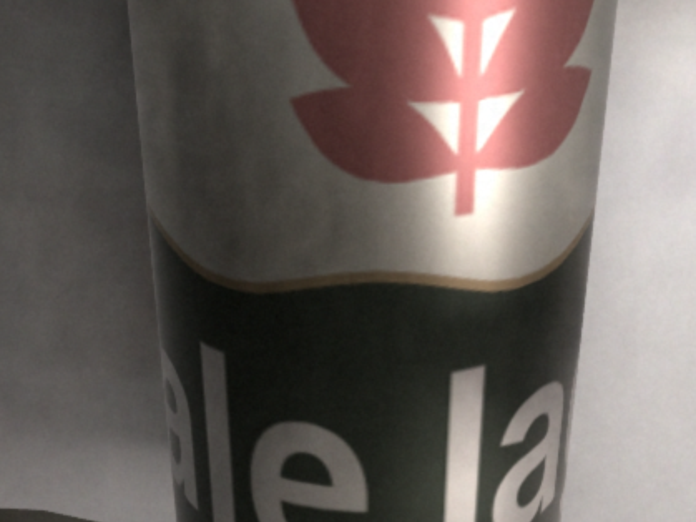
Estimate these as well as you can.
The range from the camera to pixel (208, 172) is 10.8 cm.
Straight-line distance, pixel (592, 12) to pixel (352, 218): 3.3 cm.
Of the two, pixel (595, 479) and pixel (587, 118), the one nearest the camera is pixel (587, 118).
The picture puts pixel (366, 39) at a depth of 9.6 cm.
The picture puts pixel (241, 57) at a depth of 10.0 cm.
